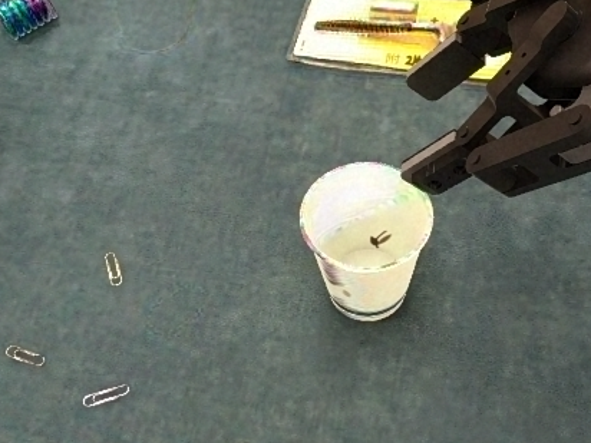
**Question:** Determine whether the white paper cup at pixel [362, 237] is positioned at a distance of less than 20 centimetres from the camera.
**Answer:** no

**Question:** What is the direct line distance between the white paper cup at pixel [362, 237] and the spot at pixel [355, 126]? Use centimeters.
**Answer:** Somewhere around 12.2 centimetres.

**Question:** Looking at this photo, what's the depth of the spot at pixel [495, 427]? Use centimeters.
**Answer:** Around 39.8 centimetres.

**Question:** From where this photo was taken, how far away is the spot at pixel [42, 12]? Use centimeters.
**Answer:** Roughly 63.7 centimetres.

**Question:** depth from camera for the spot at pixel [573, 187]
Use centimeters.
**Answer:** Its depth is about 49.3 centimetres.

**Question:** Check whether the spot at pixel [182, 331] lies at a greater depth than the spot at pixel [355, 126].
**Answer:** no

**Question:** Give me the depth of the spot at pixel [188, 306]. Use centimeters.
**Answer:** Close to 47.1 centimetres.

